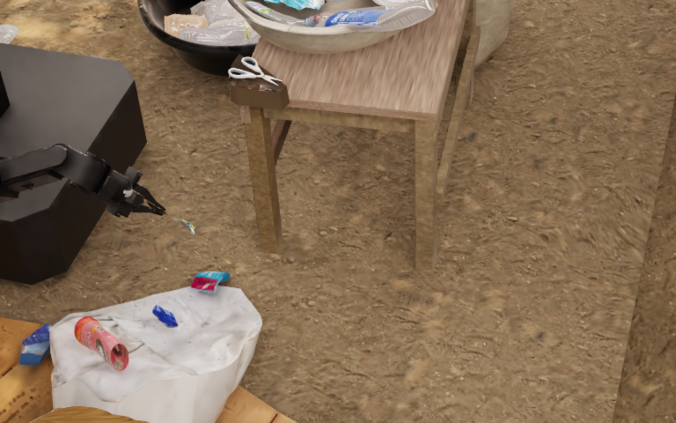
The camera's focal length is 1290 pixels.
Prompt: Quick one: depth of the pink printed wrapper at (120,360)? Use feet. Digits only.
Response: 8.9

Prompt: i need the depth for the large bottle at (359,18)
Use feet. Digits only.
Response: 8.9

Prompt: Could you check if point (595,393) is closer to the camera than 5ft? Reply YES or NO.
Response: NO

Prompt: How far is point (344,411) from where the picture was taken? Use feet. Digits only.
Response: 9.1

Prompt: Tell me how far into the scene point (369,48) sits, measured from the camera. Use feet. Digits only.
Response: 9.4

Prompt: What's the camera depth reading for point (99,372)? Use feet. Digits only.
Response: 8.9

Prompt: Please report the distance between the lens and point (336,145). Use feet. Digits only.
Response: 11.2

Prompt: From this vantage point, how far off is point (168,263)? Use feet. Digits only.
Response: 10.2

